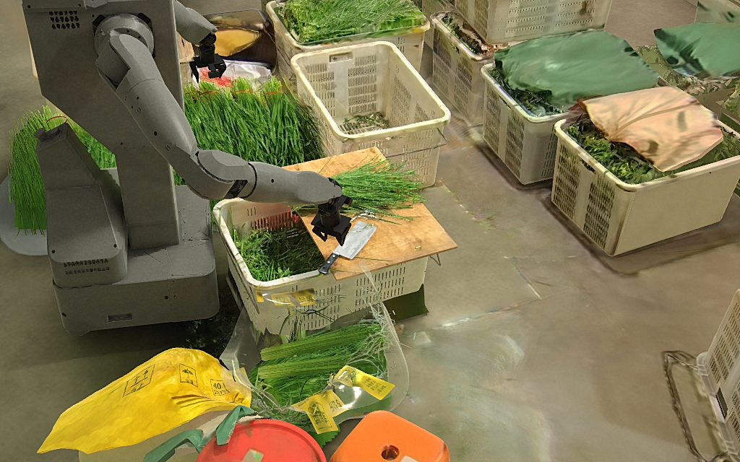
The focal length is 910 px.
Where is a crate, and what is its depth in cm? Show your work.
Pixel: (607, 190)
Endpoints: (635, 91), (655, 241)
Apparent size = sqrt((655 - 635)^2 + (241 - 91)^2) = 151 px
Physical size ≈ 58.2 cm
Depth = focal length * physical size / apparent size = 910 * 58.2 / 151 = 350.7 cm
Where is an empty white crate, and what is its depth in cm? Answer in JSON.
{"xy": [399, 118], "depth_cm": 394.4}
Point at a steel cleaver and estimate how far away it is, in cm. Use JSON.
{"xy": [347, 251], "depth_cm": 280.9}
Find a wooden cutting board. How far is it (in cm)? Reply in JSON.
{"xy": [395, 237], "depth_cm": 287.9}
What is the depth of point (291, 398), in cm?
260.2
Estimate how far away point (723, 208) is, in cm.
350.8
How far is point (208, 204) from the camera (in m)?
3.142
